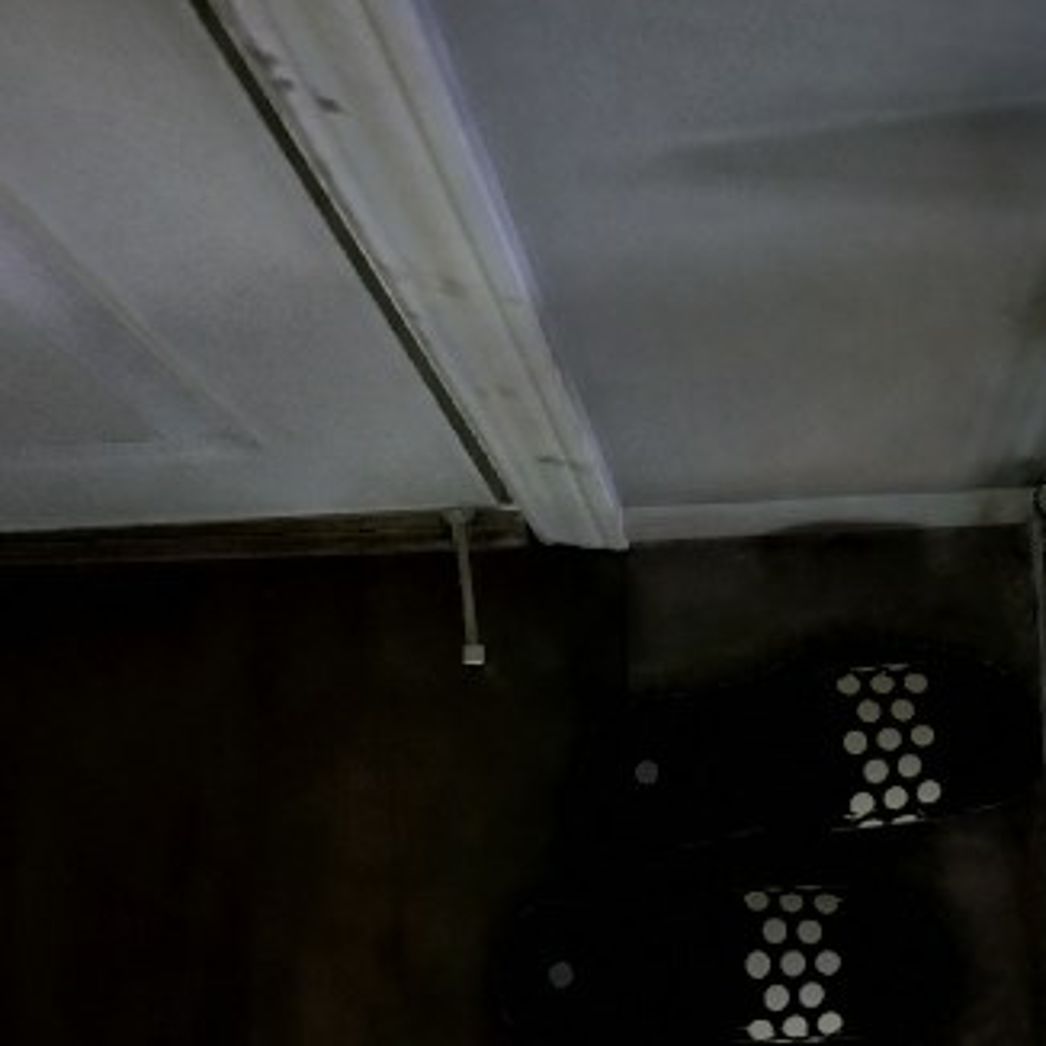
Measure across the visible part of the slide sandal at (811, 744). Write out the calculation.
Actual span ≈ 10.7 cm
Edge pixels: (801, 651), (820, 821)
Span in the image = √((820 - 801)² + (821 - 651)²) = 171 px
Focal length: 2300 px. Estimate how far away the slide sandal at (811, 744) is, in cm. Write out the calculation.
Distance = focal length × actual span / span in the image = 2300 × 10.7 / 171 = 143.9 cm
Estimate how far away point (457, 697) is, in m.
1.490
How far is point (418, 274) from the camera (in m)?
0.936
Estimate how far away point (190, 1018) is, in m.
1.437
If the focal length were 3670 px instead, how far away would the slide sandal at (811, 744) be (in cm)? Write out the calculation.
Distance = focal length × actual span / span in the image = 3670 × 10.7 / 171 = 229.6 cm
